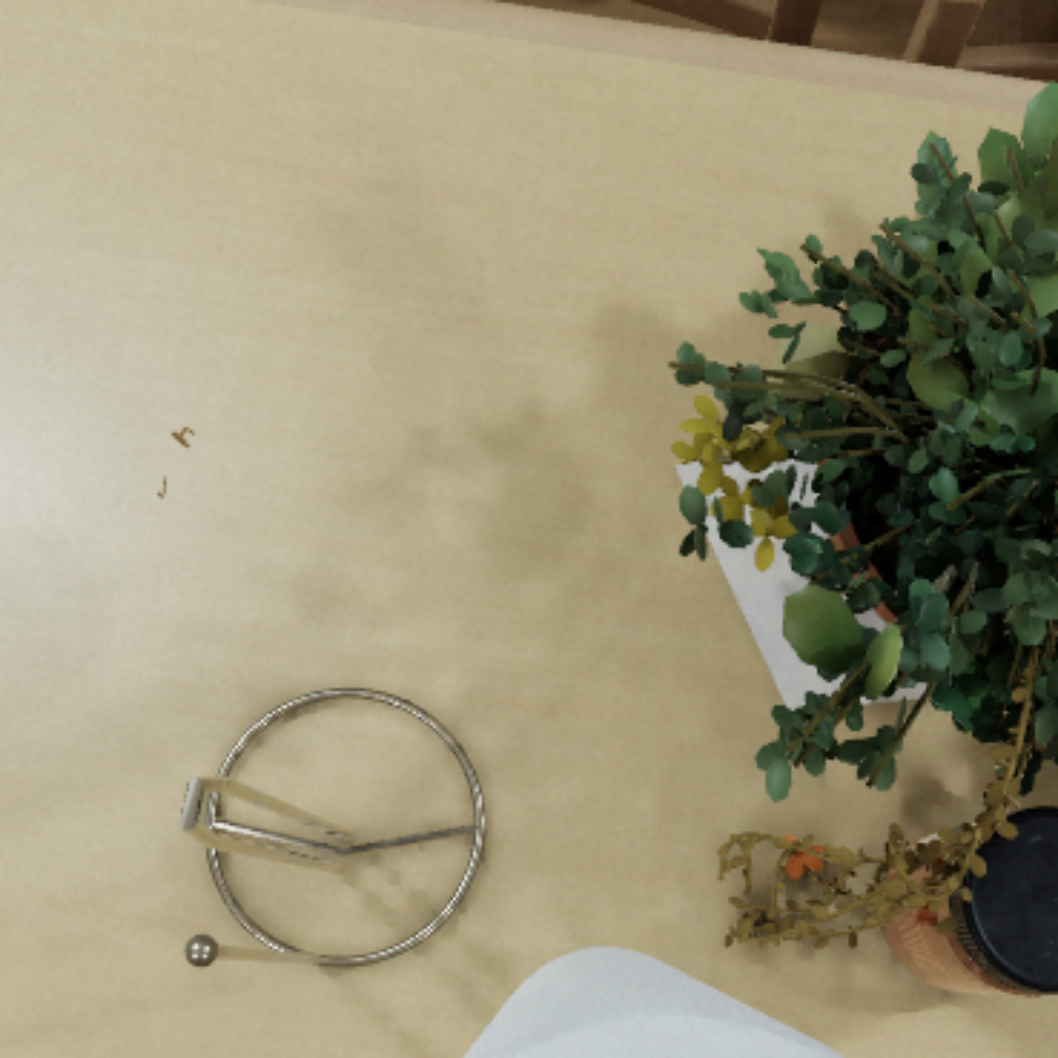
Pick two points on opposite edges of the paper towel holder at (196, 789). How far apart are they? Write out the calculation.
Actual size ≈ 13.2 cm
Edge pixels: (331, 688), (331, 966)
Apparent size = 966 − 688 = 278 px
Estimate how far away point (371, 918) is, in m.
0.650
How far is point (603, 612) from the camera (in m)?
0.684
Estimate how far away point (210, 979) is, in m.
0.642
